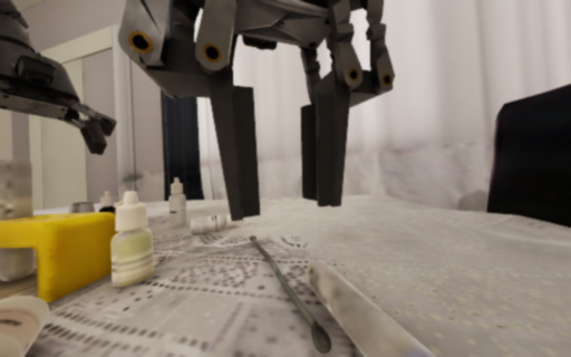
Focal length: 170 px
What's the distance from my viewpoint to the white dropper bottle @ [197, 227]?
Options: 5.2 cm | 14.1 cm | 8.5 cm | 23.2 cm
23.2 cm
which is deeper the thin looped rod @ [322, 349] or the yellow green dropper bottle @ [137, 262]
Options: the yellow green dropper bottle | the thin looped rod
the yellow green dropper bottle
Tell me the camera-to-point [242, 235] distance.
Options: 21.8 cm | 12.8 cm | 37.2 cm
21.8 cm
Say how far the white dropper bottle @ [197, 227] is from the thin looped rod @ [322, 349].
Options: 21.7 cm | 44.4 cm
21.7 cm
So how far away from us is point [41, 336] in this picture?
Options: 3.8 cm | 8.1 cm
8.1 cm
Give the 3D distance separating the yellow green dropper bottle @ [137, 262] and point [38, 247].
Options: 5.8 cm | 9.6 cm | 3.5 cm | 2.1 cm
5.8 cm
